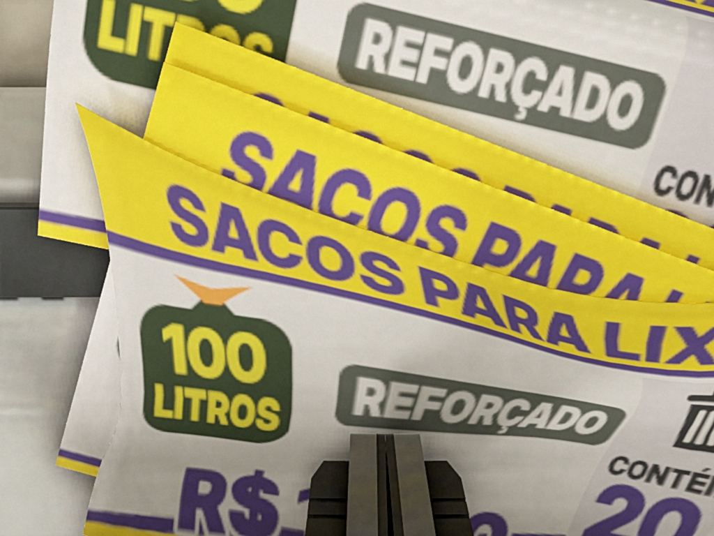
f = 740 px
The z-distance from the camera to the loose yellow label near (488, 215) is 138 millimetres.
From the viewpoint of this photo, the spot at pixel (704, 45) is 135 millimetres away.
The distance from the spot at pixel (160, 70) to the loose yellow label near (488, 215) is 65 millimetres.
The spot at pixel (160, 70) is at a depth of 131 millimetres.
